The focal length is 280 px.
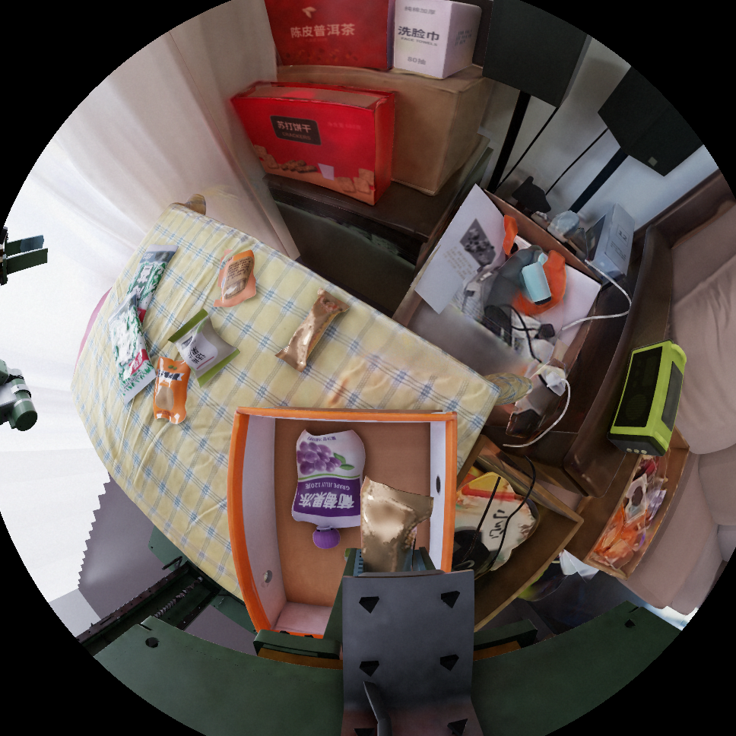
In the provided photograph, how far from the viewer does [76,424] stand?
0.56 m

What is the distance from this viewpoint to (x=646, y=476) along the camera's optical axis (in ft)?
1.14

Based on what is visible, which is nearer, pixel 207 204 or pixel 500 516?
pixel 500 516

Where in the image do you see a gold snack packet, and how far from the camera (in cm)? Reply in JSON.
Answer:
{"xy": [379, 520], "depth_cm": 11.5}

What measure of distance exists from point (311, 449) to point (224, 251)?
274 mm

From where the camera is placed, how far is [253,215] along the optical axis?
22.72 inches

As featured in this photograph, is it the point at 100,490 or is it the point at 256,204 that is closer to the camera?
the point at 256,204

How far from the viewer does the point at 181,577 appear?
530 mm

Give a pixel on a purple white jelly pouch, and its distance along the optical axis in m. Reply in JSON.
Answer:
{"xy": [335, 464], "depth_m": 0.248}

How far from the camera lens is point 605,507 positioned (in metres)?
0.35

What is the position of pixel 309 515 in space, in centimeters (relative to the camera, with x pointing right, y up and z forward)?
(-6.0, -14.6, 24.4)

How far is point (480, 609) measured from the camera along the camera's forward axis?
32.0cm

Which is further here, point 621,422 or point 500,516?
point 500,516

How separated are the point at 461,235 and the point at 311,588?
0.59 metres

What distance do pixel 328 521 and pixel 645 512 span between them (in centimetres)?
71.8

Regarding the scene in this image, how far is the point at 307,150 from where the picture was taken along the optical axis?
0.42 m

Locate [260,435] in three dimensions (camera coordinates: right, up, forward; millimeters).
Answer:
(-103, -63, 243)

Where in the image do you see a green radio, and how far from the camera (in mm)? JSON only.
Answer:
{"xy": [629, 429], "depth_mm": 234}

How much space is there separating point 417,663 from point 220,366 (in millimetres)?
319

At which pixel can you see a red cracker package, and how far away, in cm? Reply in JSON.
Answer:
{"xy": [338, 131], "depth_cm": 34.9}

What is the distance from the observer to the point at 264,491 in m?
0.25

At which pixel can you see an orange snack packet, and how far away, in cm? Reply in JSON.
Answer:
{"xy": [242, 288], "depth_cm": 29.2}
